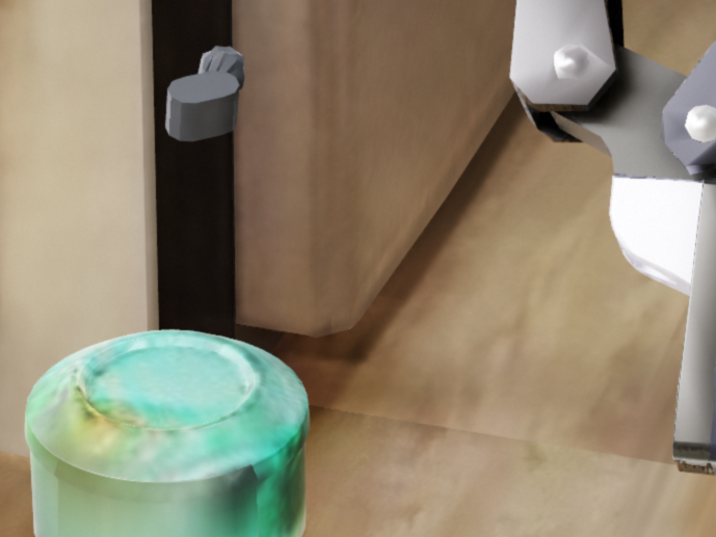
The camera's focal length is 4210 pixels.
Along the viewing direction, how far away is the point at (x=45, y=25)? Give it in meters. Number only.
2.23
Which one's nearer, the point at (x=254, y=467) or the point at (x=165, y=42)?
point at (x=254, y=467)
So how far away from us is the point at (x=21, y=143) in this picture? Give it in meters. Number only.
2.27
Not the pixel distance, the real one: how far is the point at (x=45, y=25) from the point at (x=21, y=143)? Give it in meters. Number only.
0.08
